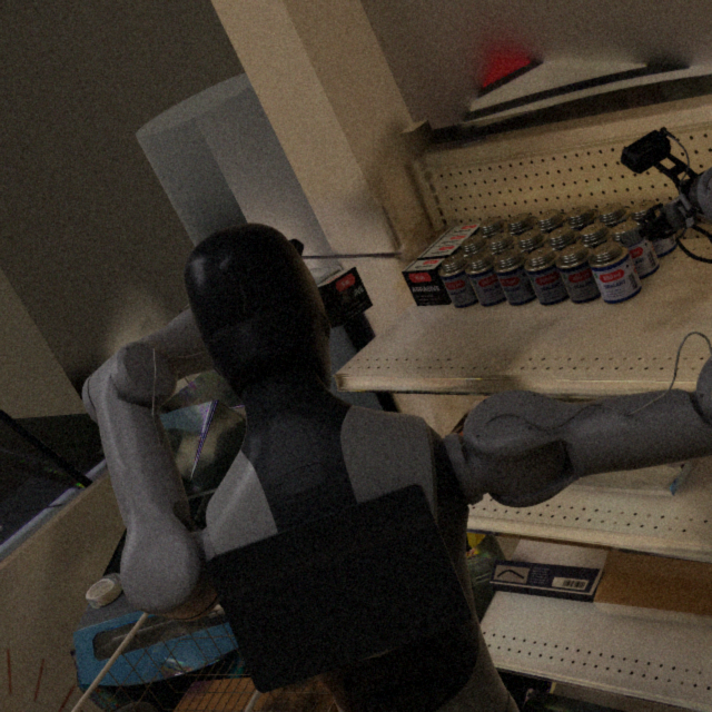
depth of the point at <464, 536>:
1.50 meters
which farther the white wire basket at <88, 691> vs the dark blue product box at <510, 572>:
the dark blue product box
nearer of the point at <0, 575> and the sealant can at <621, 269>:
the sealant can at <621, 269>
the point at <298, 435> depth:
1.42 meters
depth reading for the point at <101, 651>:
2.45 meters
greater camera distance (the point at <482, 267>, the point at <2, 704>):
the point at <2, 704>
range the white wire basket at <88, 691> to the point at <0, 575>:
0.86 meters
